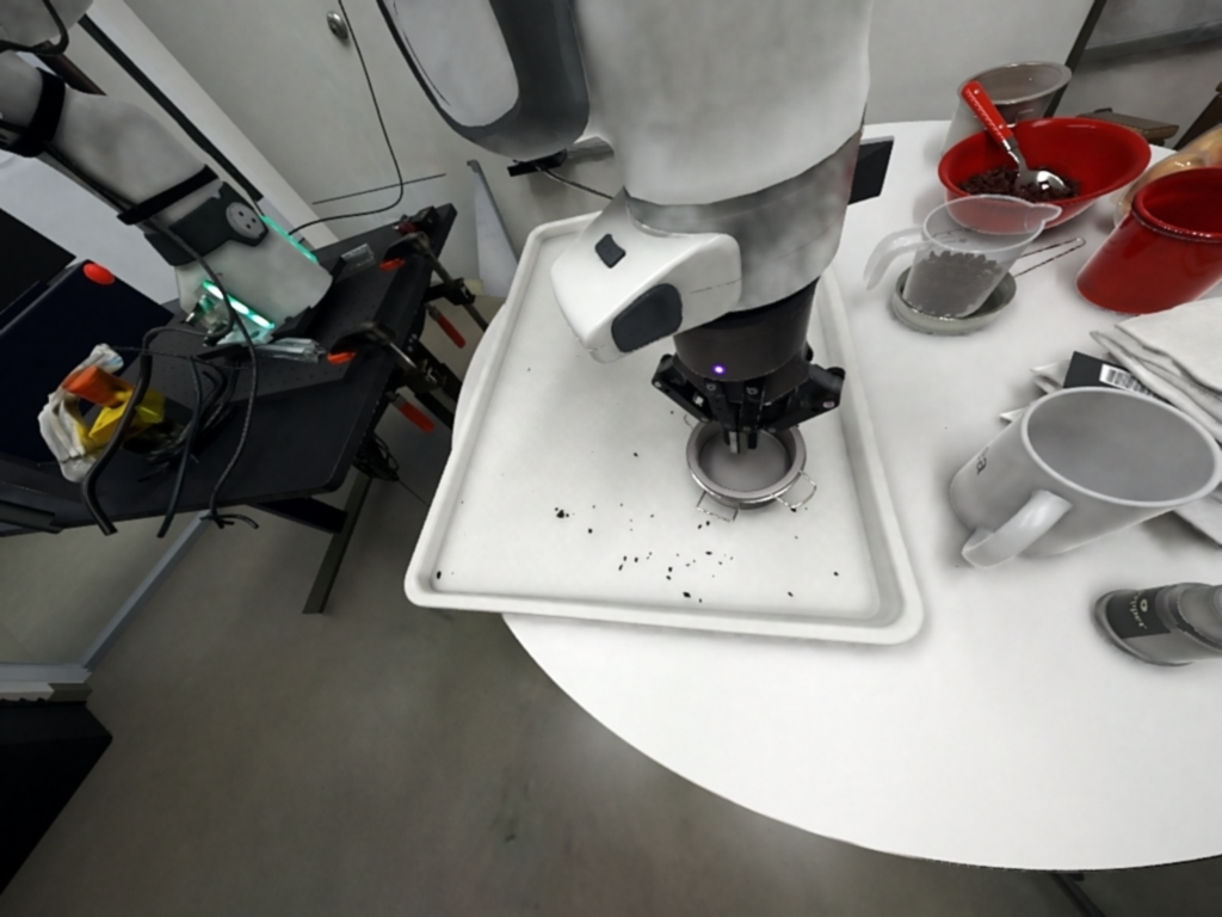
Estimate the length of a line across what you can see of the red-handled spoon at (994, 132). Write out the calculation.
Real size ~ 14.0 cm
Edges: (960, 92), (1038, 184)
Size in the image = sqrt((1038 - 960)**2 + (184 - 92)**2) = 121 px
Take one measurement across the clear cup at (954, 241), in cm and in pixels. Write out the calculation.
Real size ~ 8.8 cm
Edges: (926, 217), (999, 280)
Size in the image = sqrt((999 - 926)**2 + (280 - 217)**2) = 96 px
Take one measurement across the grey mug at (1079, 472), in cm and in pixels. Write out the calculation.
Real size ~ 9.3 cm
Edges: (1049, 394), (1104, 536)
Size in the image = sqrt((1104 - 1049)**2 + (536 - 394)**2) = 152 px
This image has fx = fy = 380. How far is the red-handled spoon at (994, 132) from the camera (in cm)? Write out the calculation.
Distance from the camera = focal length * real size / size in the image = 380 * 14.0 / 121 = 44.0 cm
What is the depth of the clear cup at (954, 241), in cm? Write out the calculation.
Distance from the camera = focal length * real size / size in the image = 380 * 8.8 / 96 = 34.8 cm
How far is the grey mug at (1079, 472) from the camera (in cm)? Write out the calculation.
Distance from the camera = focal length * real size / size in the image = 380 * 9.3 / 152 = 23.3 cm
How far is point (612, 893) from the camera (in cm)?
76.5
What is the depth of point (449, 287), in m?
0.65
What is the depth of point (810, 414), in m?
0.24
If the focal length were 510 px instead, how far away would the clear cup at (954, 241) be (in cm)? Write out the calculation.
Distance from the camera = focal length * real size / size in the image = 510 * 8.8 / 96 = 46.8 cm
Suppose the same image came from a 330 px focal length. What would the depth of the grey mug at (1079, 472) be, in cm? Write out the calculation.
Distance from the camera = focal length * real size / size in the image = 330 * 9.3 / 152 = 20.2 cm
